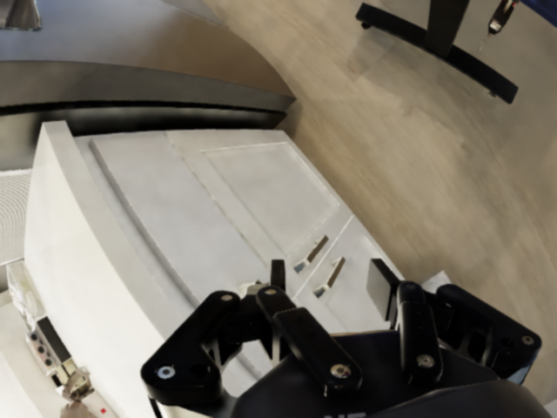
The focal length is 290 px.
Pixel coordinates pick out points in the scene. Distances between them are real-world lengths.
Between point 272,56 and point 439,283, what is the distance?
1.111m

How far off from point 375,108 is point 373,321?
0.729 m

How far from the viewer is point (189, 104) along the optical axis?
59.8 centimetres

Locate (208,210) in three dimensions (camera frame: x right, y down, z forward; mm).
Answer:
(-115, 2, 464)

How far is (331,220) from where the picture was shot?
0.796 meters

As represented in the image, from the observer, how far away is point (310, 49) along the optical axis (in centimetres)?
100.2

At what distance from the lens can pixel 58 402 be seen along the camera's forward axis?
0.478 m

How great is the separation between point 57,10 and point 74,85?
0.148m

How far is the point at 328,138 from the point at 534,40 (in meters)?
0.933

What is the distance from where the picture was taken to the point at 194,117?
25.24 inches

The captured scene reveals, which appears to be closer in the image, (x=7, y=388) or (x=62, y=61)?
(x=62, y=61)

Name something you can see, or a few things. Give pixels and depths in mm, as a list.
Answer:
- cabinet door (267, 171): 722 mm

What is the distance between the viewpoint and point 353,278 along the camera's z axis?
688 mm

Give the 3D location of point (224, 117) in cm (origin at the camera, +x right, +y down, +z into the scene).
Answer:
(-14.5, -25.0, 74.8)

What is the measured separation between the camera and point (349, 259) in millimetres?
736

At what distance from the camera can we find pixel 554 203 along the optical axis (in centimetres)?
73.0

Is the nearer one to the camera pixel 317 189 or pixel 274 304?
pixel 274 304

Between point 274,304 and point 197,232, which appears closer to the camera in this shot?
point 274,304
